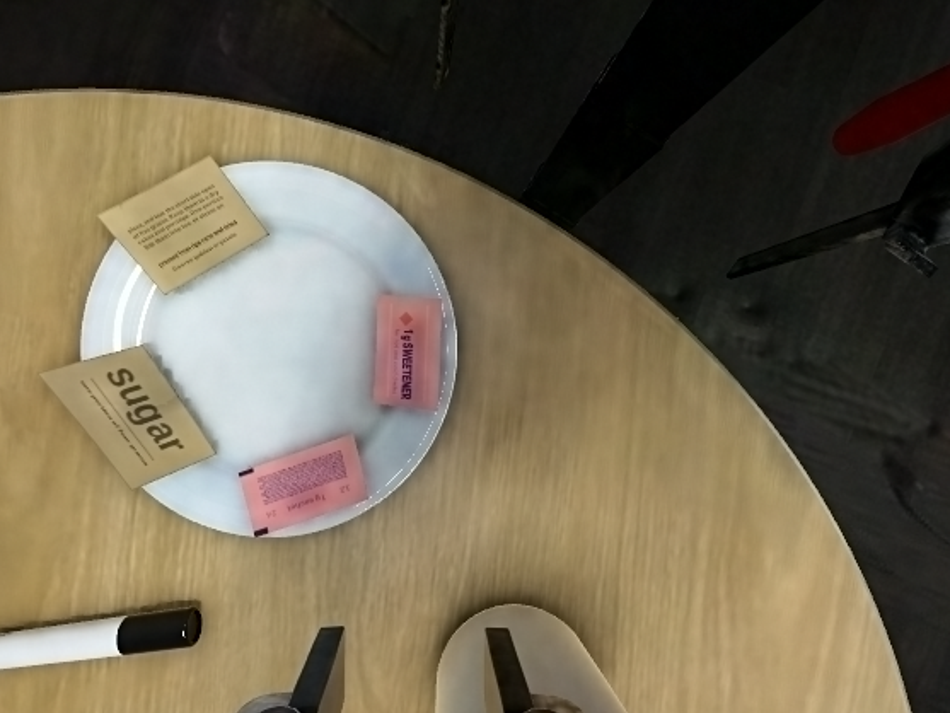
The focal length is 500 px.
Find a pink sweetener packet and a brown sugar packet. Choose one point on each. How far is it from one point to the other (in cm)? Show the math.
Pink sweetener packet: at (398, 330), depth ≈ 25.3 cm
Brown sugar packet: at (121, 379), depth ≈ 25.3 cm
Gap across the image ≈ 14.1 cm
Depth gap = 25.3 − 25.3 = 0.0 cm
Total distance = √(gap across the image² + depth gap²) = √(14.1² + 0.0²) = 14.1 cm
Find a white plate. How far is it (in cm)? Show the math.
Pixel: (248, 388)
Edges: (177, 393), (439, 271)
Size in the image = √((439 − 177)² + (393 − 271)²) = 289 px
True size ≈ 15.1 cm
Depth = focal length × true size ÷ size in the image = 500 × 15.1 ÷ 289 = 26.1 cm
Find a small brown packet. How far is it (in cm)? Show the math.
Pixel: (176, 229)
Edges: (131, 255), (238, 192)
Size in the image = √((238 − 131)² + (255 − 192)²) = 124 px
True size ≈ 6.2 cm
Depth = focal length × true size ÷ size in the image = 500 × 6.2 ÷ 124 = 25.0 cm
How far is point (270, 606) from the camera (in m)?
0.269
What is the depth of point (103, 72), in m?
0.968
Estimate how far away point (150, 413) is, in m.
0.254
